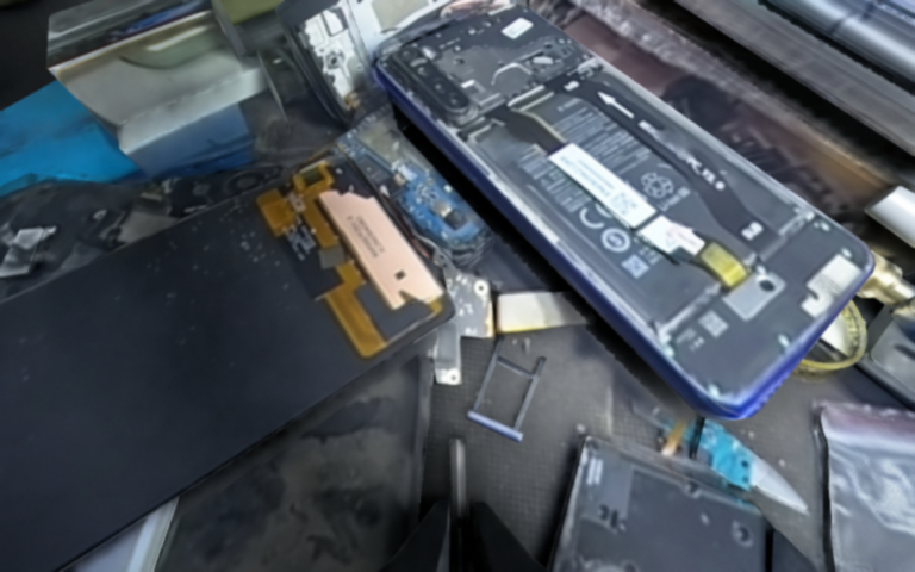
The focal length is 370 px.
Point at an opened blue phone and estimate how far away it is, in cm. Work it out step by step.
Location: (583, 176)
Endpoints: (424, 37), (808, 350)
Apparent size = sqrt((808 - 424)**2 + (350 - 37)**2) = 495 px
True size ~ 15.4 cm
Distance from the camera = focal length * true size / apparent size = 370 * 15.4 / 495 = 11.5 cm
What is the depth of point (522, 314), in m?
0.113
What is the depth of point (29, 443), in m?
0.085
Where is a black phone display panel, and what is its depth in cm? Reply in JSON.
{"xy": [186, 325], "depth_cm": 9.8}
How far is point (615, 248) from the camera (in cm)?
10.1
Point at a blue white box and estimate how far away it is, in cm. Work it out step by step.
Location: (187, 145)
Endpoints: (128, 157), (275, 89)
Apparent size = sqrt((275 - 128)**2 + (157 - 89)**2) = 162 px
True size ~ 5.4 cm
Distance from the camera = focal length * true size / apparent size = 370 * 5.4 / 162 = 12.3 cm
